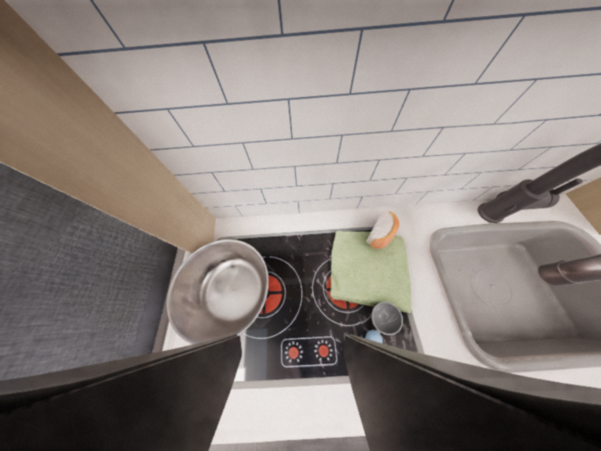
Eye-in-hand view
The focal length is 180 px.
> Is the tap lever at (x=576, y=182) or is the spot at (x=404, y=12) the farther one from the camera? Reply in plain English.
I think the tap lever at (x=576, y=182).
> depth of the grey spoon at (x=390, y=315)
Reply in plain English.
The camera is 23.3 cm from the grey spoon at (x=390, y=315).
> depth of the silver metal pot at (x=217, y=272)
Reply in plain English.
The depth is 27.0 cm.
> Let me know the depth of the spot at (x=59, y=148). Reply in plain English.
Roughly 11.4 cm from the viewpoint.
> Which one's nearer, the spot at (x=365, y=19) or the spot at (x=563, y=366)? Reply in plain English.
Pretty sure it's the spot at (x=365, y=19).
